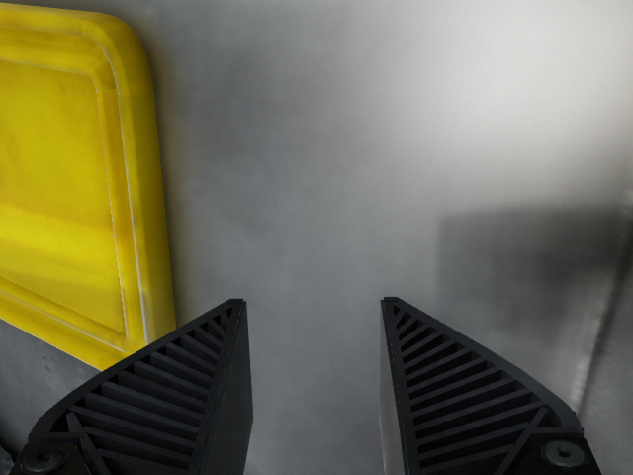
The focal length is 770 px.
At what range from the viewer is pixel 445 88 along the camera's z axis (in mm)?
153

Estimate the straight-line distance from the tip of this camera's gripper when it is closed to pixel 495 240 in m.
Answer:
0.04

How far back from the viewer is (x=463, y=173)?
0.512 ft

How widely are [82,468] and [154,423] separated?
0.01 metres

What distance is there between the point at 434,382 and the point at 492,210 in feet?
0.17

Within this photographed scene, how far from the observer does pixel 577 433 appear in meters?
0.10

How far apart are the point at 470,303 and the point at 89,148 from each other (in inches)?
4.95

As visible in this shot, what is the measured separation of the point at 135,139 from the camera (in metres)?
0.21

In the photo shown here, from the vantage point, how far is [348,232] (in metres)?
0.18

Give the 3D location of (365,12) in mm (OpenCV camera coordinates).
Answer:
(10, -47, 159)

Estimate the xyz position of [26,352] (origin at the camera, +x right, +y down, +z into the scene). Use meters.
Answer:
(-0.115, 0.046, 0.307)

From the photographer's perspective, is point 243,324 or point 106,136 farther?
point 106,136

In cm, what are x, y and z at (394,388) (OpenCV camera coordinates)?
(1.2, 2.2, 11.4)

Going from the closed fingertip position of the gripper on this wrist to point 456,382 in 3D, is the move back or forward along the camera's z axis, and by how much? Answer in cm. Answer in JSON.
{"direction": "back", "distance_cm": 3.2}

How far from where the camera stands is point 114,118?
21.5 cm

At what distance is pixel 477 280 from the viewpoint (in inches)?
6.38

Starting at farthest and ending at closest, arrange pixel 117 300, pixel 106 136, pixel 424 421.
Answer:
pixel 117 300 → pixel 106 136 → pixel 424 421

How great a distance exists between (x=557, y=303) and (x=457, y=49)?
0.05 meters

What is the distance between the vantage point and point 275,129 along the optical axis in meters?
0.18

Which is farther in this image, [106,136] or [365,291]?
[106,136]

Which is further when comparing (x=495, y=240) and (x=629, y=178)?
(x=495, y=240)

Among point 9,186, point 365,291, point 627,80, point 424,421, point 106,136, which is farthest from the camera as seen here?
point 9,186

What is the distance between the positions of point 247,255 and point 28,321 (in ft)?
0.39

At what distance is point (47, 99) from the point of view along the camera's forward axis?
0.23 meters

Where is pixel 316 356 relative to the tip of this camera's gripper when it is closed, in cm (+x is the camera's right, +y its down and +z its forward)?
(0.0, 0.8, 5.4)

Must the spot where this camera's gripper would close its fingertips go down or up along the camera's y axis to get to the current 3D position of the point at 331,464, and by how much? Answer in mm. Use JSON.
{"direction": "down", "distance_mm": 39}

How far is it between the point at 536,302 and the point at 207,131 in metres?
0.10
